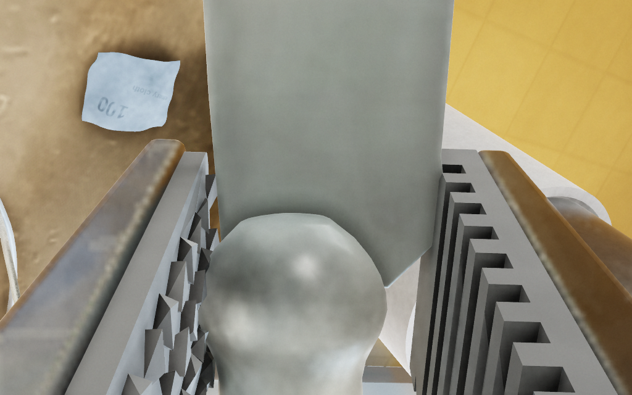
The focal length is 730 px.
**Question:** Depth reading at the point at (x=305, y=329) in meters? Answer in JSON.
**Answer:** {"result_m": 0.061}

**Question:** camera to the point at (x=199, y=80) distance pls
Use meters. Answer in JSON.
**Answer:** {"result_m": 0.449}

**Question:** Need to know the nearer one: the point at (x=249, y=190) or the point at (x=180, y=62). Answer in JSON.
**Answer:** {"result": "point at (x=249, y=190)"}

